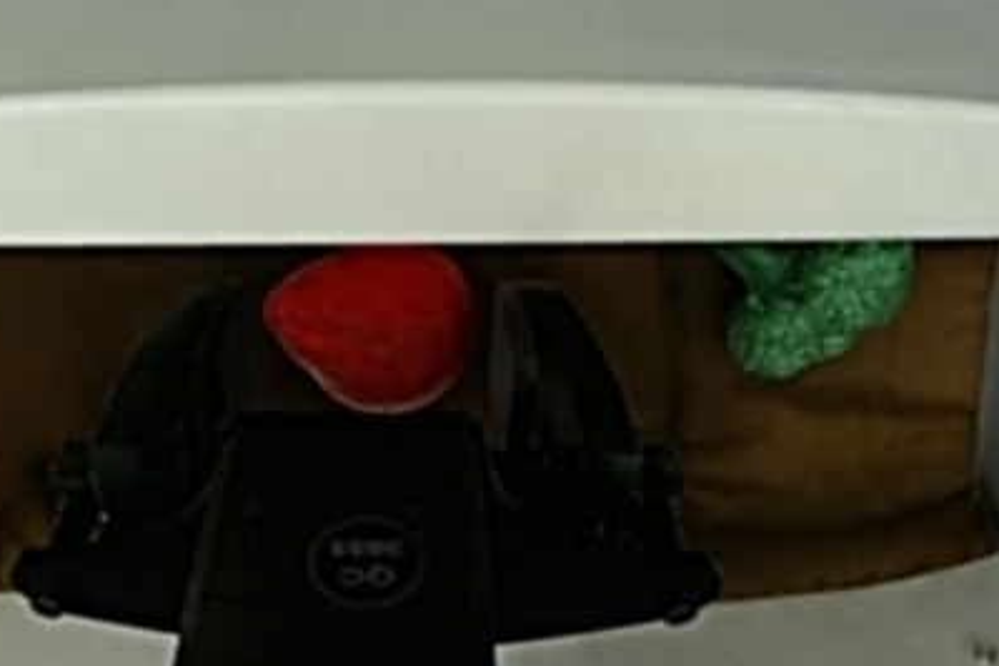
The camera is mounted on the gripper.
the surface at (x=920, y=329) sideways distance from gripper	Right by 13 cm
